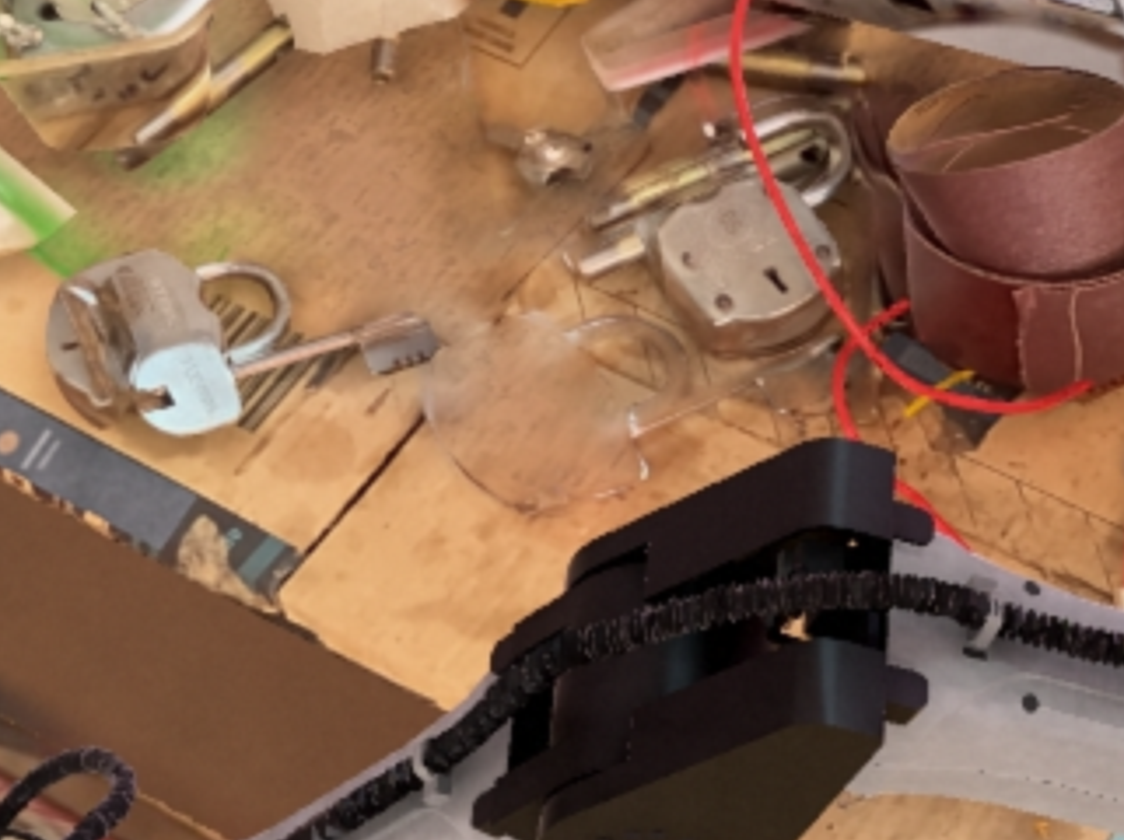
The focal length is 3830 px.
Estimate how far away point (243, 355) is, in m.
1.56
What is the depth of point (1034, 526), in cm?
148.6
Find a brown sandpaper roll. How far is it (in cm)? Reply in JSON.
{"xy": [1038, 187], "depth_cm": 145.6}
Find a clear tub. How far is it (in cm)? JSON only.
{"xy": [61, 71], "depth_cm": 156.0}
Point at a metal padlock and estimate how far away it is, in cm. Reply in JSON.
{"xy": [131, 323], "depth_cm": 156.9}
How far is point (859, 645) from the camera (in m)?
1.00
